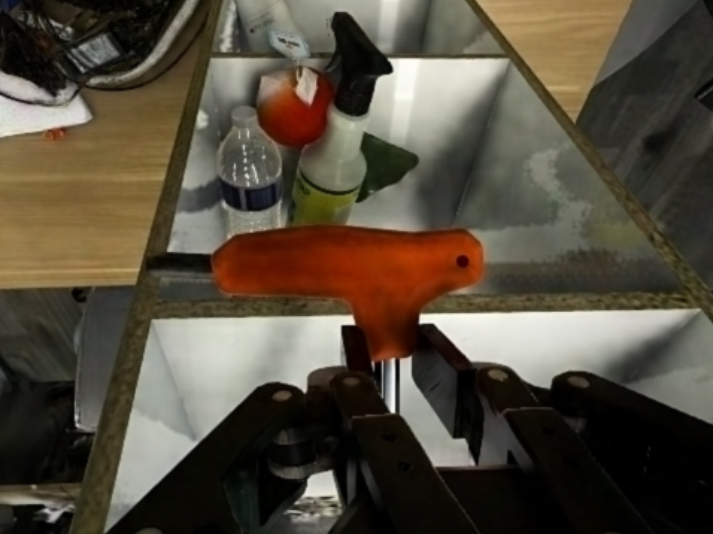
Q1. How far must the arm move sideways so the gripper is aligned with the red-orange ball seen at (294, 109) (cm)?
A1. 2.7 to the left

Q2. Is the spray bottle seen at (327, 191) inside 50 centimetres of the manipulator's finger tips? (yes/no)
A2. Yes

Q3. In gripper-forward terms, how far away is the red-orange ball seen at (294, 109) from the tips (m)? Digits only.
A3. 0.278

